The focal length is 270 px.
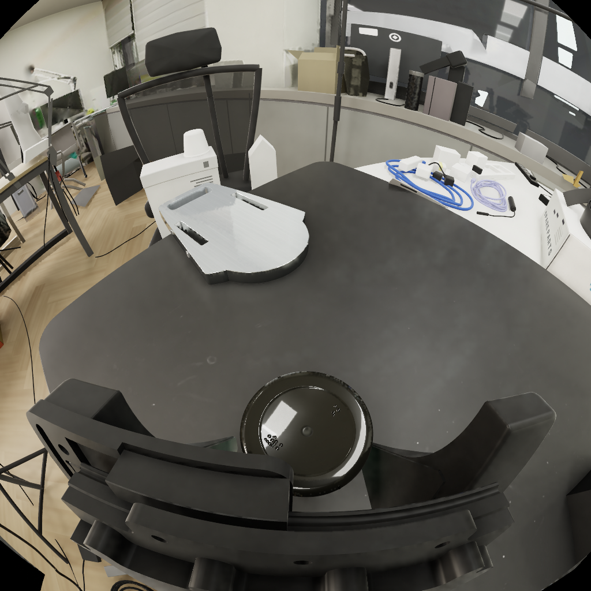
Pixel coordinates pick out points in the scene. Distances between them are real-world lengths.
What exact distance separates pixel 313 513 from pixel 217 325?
26.9 cm

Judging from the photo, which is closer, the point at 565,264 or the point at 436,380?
the point at 436,380

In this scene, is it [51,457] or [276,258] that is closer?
[276,258]

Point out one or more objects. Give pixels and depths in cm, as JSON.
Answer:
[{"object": "light grey plate", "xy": [255, 230], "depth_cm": 36.5}, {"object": "green bottle", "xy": [313, 440], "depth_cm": 11.2}]

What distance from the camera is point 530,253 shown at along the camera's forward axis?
16.55 inches

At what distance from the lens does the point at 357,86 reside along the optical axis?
119.3cm

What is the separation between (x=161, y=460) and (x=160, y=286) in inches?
13.07

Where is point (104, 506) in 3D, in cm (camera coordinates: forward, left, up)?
(2.7, 3.2, -3.5)

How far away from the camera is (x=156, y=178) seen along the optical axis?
672mm

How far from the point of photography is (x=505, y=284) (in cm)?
32.9

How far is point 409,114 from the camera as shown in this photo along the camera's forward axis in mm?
1094

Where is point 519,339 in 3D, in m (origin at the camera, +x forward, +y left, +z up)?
(0.266, -0.296, -0.058)

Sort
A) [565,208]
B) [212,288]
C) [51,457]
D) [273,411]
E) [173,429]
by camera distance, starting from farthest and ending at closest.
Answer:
[51,457] → [565,208] → [212,288] → [173,429] → [273,411]

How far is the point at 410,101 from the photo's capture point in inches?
41.63

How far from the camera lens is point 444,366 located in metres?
0.251

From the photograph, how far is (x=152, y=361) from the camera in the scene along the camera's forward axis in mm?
255

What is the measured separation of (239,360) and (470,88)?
1.550 m

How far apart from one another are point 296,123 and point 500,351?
5.665ft
